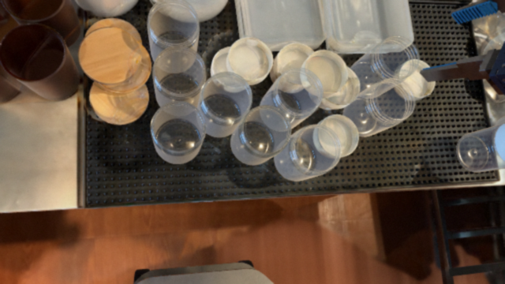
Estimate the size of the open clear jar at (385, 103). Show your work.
Real size ≈ 10.3 cm
Edge pixels: (344, 124), (412, 90)
Apparent size = √((412 − 344)² + (124 − 90)²) = 76 px
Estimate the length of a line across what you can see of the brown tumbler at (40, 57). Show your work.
Real size ≈ 10.0 cm
Edge pixels: (6, 34), (78, 84)
Apparent size = √((78 − 6)² + (84 − 34)²) = 88 px
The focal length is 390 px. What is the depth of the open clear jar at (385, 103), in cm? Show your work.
Depth = focal length × real size ÷ apparent size = 390 × 10.3 ÷ 76 = 52.9 cm
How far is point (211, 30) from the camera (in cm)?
56.8
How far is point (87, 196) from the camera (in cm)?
49.2
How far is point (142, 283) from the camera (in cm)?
99.1
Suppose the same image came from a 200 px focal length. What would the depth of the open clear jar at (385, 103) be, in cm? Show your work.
Depth = focal length × real size ÷ apparent size = 200 × 10.3 ÷ 76 = 27.1 cm
